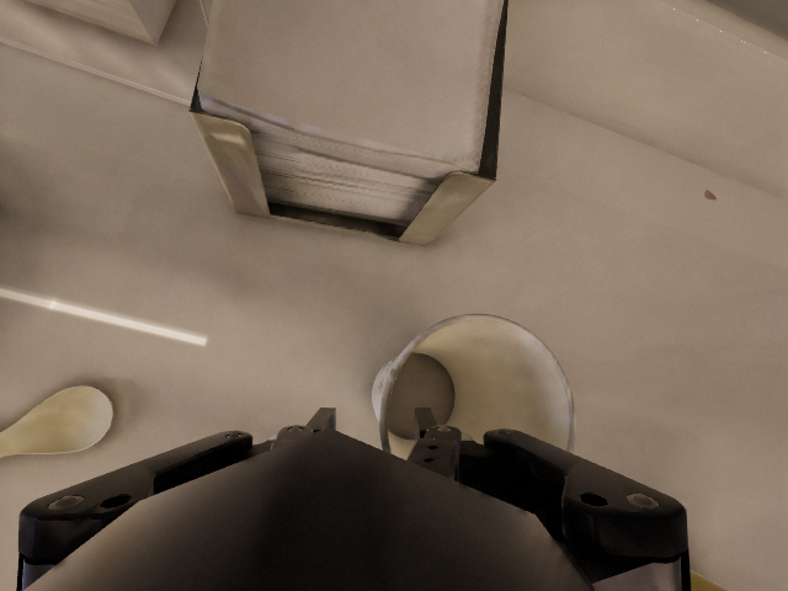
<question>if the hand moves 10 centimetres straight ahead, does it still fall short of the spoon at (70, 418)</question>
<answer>No.</answer>
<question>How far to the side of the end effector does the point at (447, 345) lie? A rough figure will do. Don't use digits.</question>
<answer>Four centimetres to the right.</answer>
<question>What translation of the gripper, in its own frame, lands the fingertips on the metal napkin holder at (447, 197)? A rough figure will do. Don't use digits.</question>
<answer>Four centimetres to the right, twelve centimetres up, three centimetres forward.</answer>
